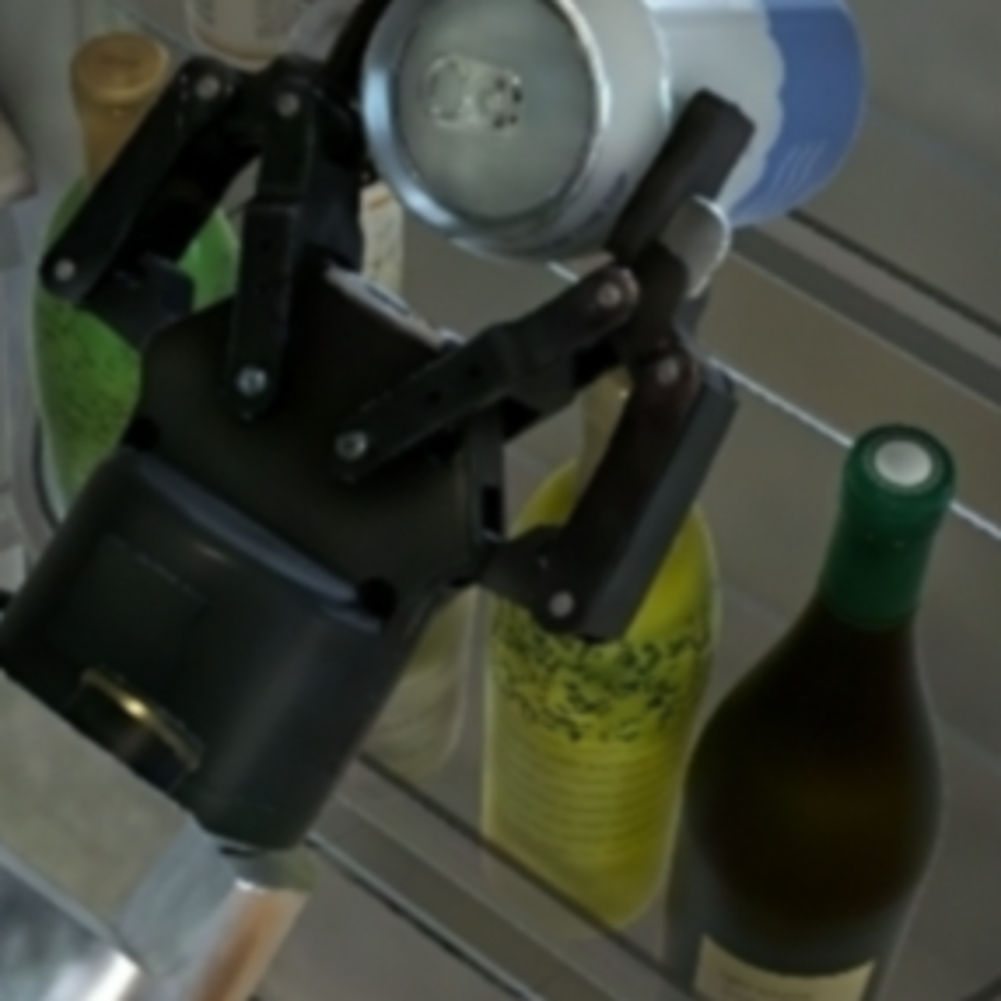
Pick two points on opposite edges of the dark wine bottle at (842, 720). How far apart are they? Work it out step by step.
Real size ≈ 6.2 cm
Endpoints: (721, 701), (937, 735)
Apparent size = √((937 - 721)² + (735 - 701)²) = 219 px
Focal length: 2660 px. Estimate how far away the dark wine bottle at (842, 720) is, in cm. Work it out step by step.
Distance from the camera = focal length · real size / apparent size = 2660 · 6.2 / 219 = 75.3 cm
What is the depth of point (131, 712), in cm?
44.1
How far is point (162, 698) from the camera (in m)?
0.496
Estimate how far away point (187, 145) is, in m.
0.538
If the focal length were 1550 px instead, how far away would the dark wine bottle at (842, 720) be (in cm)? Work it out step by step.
Distance from the camera = focal length · real size / apparent size = 1550 · 6.2 / 219 = 43.9 cm
